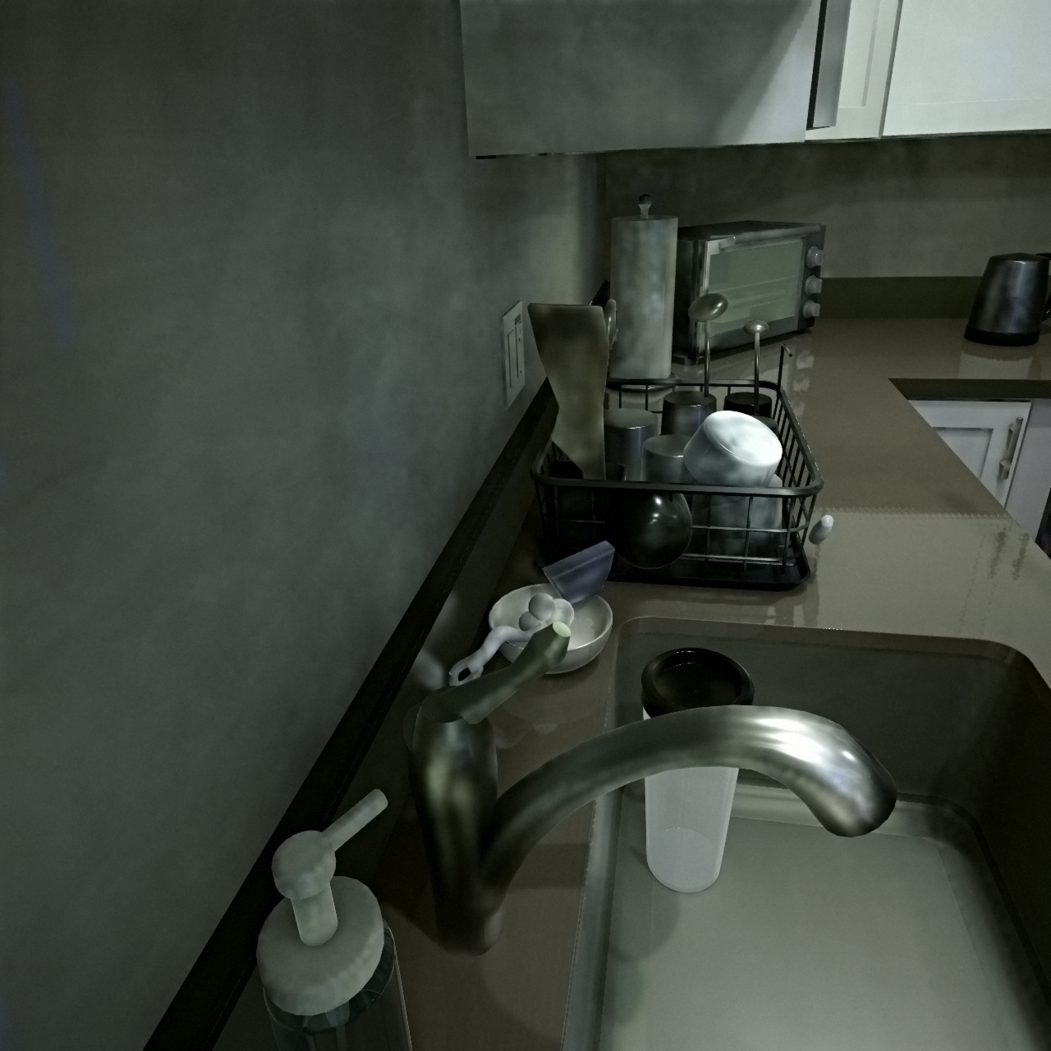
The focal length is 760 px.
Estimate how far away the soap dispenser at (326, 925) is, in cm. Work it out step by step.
True size ≈ 5.6 cm
Edge pixels: (260, 933), (384, 920)
Apparent size = √((384 − 260)² + (933 − 920)²) = 125 px
Distance = focal length × true size ÷ apparent size = 760 × 5.6 ÷ 125 = 34.0 cm
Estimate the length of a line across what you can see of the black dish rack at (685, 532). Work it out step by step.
True size ≈ 31.0 cm
Edge pixels: (542, 444), (806, 441)
Apparent size = √((806 − 542)² + (444 − 441)²) = 264 px
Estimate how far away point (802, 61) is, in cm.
61.8
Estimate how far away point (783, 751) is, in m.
0.360
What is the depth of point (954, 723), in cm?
77.7
